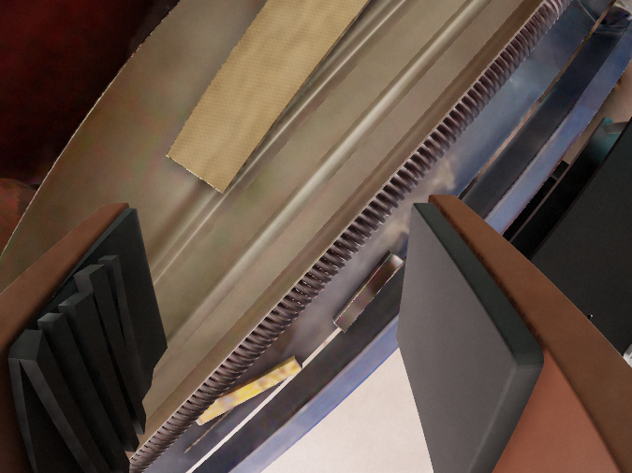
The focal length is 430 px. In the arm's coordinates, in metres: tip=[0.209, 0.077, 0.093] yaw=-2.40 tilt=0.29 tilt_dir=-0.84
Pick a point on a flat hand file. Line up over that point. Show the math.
Flat hand file: pixel (214, 127)
Where the gripper would land: (285, 232)
Error right in the image ≈ -0.020 m
Error up in the image ≈ 0.031 m
Image right, in the arm's axes = (cos(yaw), sin(yaw)) = (cos(-2.40), sin(-2.40)) = (-0.737, -0.675)
Image up, in the arm's axes = (-sin(yaw), cos(yaw)) = (0.675, -0.737)
Move = error right × image right + error up × image up = -0.020 × (-0.737, -0.675) + 0.031 × (0.675, -0.737) = (0.036, -0.009) m
New position = tip + move = (0.209, 0.077) + (0.036, -0.009) = (0.245, 0.068) m
Distance to move = √(0.036² + (-0.009)²) = 0.037 m
Already lined up (within 0.02 m)? 0.037 ≥ 0.02, so no
